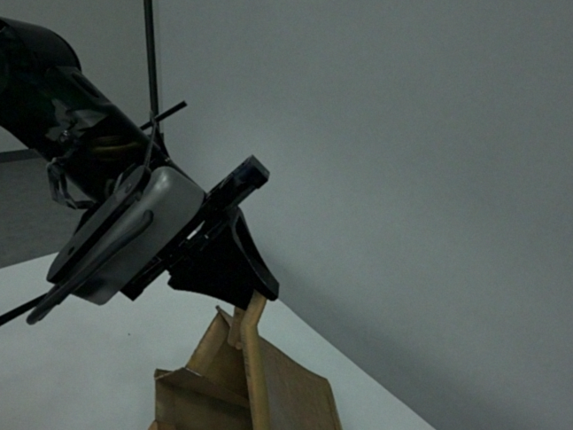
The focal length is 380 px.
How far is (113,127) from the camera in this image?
244mm

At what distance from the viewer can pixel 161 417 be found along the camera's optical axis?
0.494m

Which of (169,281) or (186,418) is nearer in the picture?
(169,281)

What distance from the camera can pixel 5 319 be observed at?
373 millimetres

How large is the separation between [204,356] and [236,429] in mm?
123

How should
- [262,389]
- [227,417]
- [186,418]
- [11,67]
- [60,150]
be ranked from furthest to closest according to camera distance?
[227,417] > [186,418] > [262,389] > [60,150] > [11,67]

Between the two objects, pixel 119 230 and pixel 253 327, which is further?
pixel 253 327

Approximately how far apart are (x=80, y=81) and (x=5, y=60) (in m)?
0.038

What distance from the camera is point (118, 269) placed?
201mm

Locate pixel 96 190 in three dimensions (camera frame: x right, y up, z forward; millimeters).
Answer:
(-120, 16, 246)

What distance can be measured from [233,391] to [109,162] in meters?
0.396

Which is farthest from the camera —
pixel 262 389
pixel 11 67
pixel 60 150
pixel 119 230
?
pixel 262 389

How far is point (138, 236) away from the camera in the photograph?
186 millimetres

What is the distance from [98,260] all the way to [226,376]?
39.2 cm

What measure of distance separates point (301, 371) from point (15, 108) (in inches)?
20.98

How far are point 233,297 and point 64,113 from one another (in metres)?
0.163

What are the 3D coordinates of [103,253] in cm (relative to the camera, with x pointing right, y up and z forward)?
(-8.6, -1.8, 18.3)

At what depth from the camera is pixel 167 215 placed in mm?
192

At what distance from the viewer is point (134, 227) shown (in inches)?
7.26

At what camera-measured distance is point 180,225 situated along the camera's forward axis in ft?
0.647

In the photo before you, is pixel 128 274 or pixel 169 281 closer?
pixel 128 274

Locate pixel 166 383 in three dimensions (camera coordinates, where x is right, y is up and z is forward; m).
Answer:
(-0.171, -0.239, 0.551)

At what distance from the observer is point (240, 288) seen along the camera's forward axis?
0.301 metres
